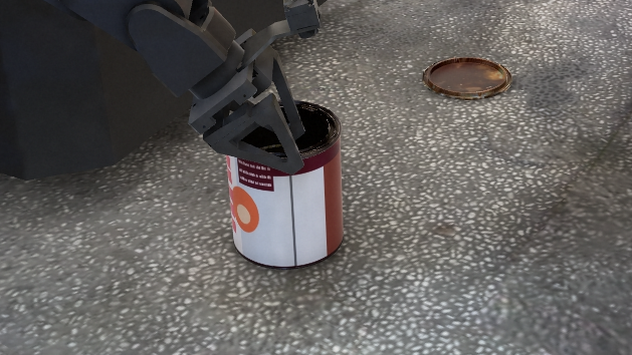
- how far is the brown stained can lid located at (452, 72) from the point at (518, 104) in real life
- about 0.107 metres
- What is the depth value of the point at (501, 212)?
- about 1.192 metres
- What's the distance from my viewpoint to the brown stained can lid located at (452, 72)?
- about 1.451 metres
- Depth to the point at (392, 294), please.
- about 1.086 metres
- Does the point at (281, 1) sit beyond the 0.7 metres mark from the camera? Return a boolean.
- true
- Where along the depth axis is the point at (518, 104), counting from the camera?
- about 1.380 metres
